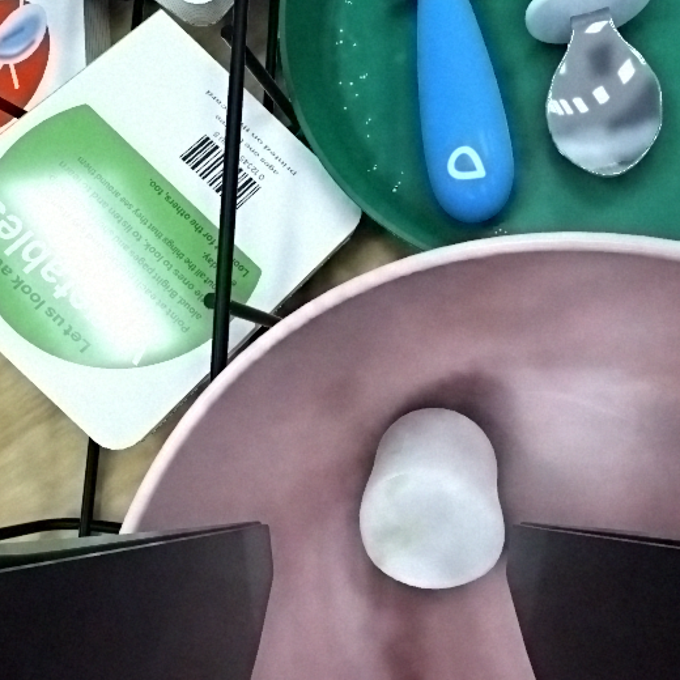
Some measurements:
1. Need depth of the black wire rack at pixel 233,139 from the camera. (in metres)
0.126 m.
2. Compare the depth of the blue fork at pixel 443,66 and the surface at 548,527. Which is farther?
The blue fork at pixel 443,66.
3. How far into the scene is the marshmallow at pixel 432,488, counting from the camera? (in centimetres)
11.1 cm.
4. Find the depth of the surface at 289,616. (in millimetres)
128 mm.
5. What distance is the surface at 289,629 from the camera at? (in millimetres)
127 mm.
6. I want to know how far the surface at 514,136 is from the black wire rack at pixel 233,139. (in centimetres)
8.1 cm.
